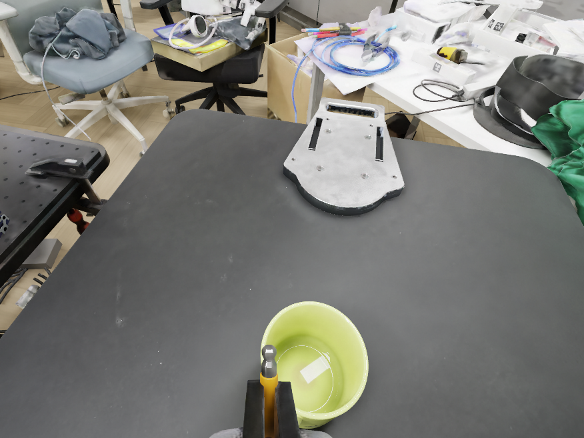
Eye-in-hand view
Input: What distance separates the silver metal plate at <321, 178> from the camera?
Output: 483 millimeters
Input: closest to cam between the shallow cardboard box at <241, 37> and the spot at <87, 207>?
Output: The spot at <87, 207>
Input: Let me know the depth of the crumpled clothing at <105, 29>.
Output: 1213 millimeters
